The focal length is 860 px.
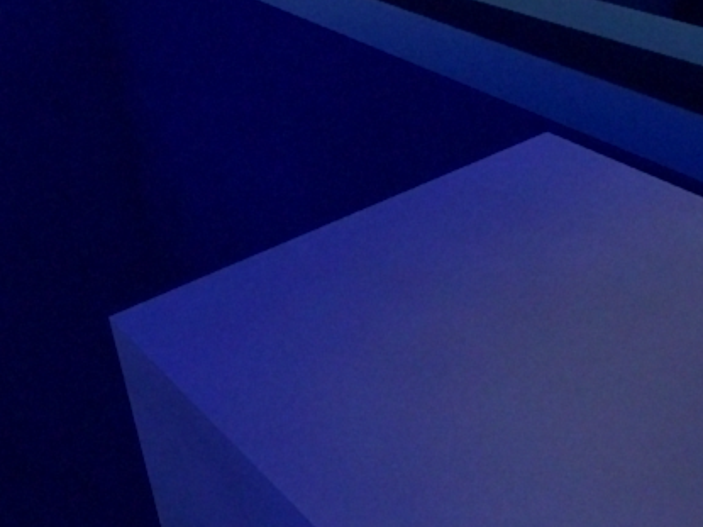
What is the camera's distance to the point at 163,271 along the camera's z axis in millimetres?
413

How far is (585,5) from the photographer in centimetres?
26.3

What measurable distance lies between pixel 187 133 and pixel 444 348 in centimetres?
23.2

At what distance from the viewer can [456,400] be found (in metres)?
0.11

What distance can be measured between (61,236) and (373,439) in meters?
0.30

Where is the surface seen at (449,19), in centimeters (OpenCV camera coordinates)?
(3.1, -7.7, 28.1)

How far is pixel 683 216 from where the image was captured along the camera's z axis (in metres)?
0.15

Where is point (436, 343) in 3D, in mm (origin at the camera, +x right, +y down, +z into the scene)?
(12, 12, 124)

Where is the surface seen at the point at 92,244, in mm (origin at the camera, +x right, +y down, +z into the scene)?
(-115, -8, 387)

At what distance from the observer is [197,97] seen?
31.6 centimetres

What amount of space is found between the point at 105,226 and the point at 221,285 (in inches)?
10.46

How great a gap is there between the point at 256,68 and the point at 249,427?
0.18 metres

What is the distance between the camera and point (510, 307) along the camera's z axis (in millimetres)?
131

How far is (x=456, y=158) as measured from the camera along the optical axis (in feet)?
0.70

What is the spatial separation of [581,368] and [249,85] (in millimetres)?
191

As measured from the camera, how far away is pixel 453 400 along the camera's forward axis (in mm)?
114

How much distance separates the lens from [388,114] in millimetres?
230

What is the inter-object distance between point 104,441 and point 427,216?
33.2 cm
